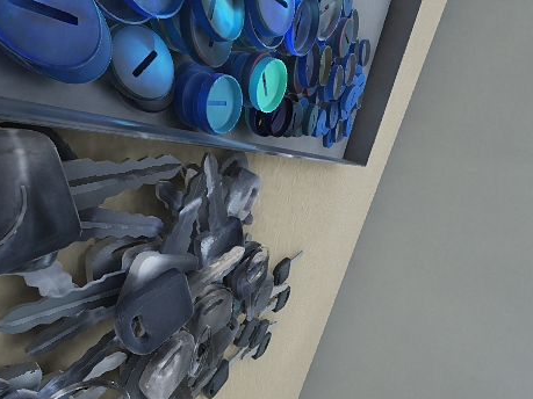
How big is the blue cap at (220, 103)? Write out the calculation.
True span ~ 1.8 cm
Opposite edges: (220, 73), (220, 133)
Span in the image = 133 - 73 = 60 px
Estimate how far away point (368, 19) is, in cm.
19.6
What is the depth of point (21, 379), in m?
0.07
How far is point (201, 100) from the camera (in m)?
0.08
